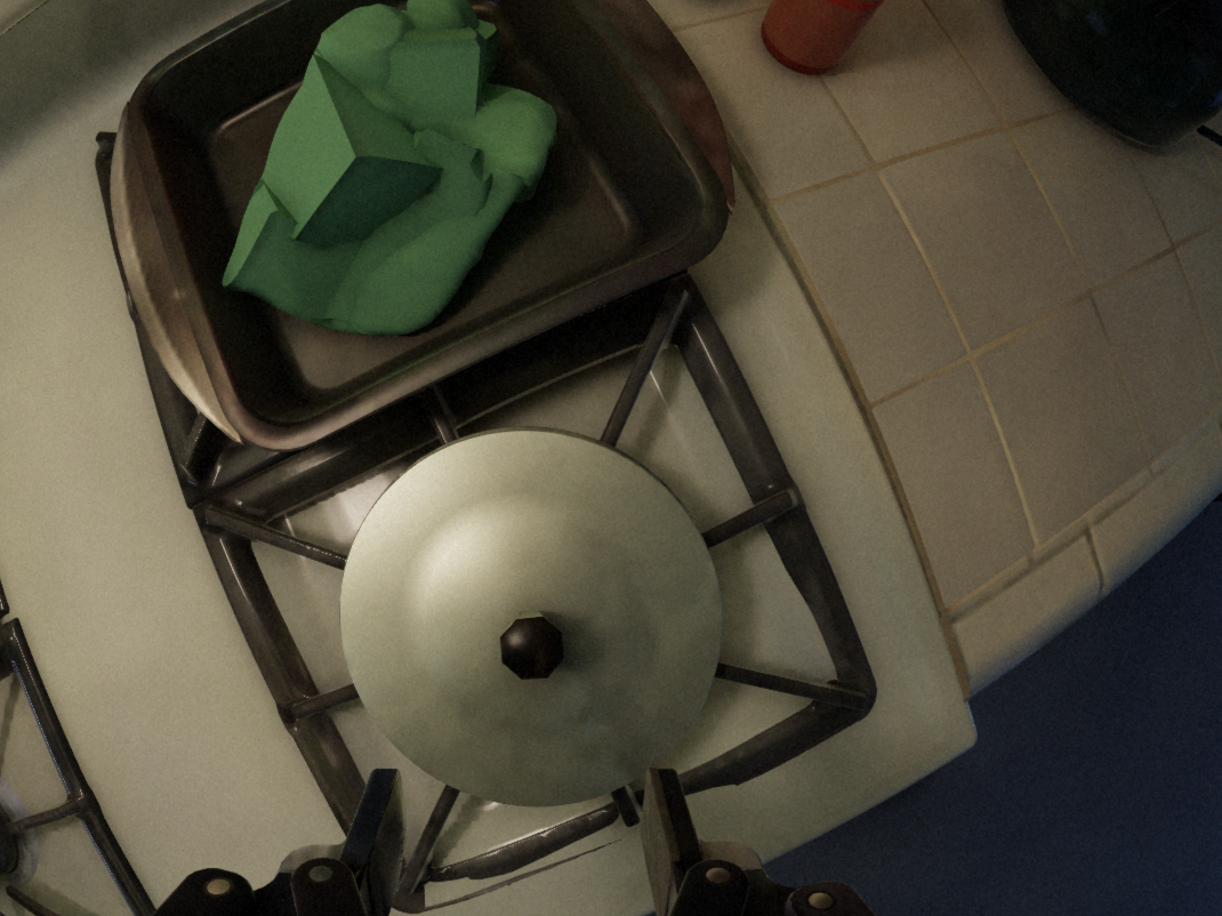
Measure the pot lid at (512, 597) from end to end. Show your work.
Physical size ≈ 15.4 cm
Edges: (394, 479), (668, 753)
Apparent size = √((668 − 394)² + (753 − 479)²) = 387 px
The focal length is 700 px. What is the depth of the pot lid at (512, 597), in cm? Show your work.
Distance = focal length × physical size / apparent size = 700 × 15.4 / 387 = 27.9 cm
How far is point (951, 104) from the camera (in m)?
0.300
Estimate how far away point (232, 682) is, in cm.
31.3
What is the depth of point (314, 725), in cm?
30.8
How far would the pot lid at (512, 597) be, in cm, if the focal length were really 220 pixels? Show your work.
Distance = focal length × physical size / apparent size = 220 × 15.4 / 387 = 8.8 cm
